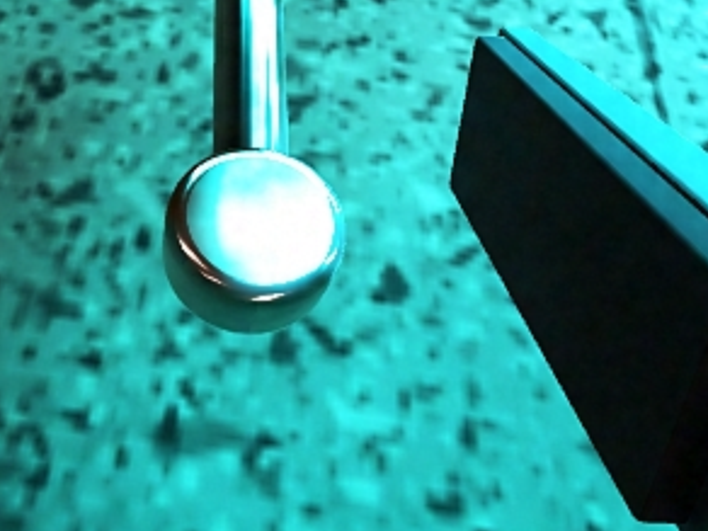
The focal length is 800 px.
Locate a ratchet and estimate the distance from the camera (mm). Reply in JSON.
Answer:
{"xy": [265, 272], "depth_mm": 108}

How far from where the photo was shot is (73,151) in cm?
21.7

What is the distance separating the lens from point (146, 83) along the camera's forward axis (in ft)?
0.77

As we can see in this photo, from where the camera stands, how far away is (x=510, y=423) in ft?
0.68

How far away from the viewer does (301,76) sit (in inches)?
9.76

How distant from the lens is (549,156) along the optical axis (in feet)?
0.25

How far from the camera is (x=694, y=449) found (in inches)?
2.23

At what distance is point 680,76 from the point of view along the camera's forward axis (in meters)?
0.28
